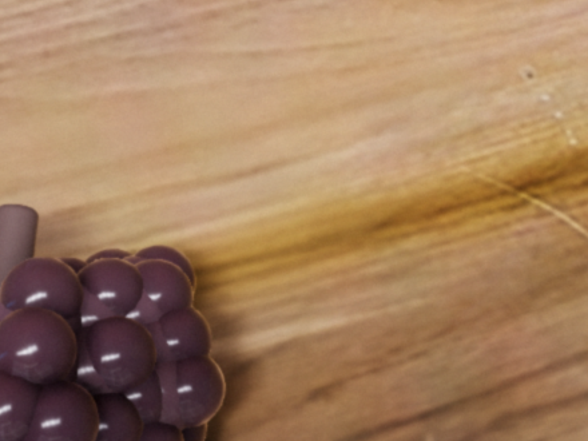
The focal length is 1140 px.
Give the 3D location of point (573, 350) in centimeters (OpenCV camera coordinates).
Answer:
(7.7, 3.6, 31.2)

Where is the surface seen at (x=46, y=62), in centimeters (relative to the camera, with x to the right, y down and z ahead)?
(-7.3, -4.6, 33.9)

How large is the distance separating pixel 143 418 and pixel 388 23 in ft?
0.46

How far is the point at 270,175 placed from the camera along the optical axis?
328mm

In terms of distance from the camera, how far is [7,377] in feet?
0.85

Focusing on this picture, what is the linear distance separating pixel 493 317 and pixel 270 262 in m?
0.06

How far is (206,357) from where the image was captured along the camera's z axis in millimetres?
290

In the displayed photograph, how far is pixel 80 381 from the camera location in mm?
272

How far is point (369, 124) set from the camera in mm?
332

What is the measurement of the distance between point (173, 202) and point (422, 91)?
0.261 feet

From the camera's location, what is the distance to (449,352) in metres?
0.31

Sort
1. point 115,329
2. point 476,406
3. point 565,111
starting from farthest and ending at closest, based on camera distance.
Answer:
1. point 565,111
2. point 476,406
3. point 115,329

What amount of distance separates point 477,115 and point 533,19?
36 millimetres

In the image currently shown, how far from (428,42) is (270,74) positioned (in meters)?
0.05

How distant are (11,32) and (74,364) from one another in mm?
119

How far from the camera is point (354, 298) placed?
318 millimetres

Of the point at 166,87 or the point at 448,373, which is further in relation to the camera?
the point at 166,87

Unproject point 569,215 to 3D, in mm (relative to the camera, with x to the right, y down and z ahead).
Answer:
(79, -1, 323)

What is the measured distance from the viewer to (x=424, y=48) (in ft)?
1.11

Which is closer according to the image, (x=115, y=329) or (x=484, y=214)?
(x=115, y=329)

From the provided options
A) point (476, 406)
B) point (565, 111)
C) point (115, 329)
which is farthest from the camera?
point (565, 111)

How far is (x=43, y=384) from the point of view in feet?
0.86

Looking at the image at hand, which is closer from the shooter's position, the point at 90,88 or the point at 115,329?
the point at 115,329
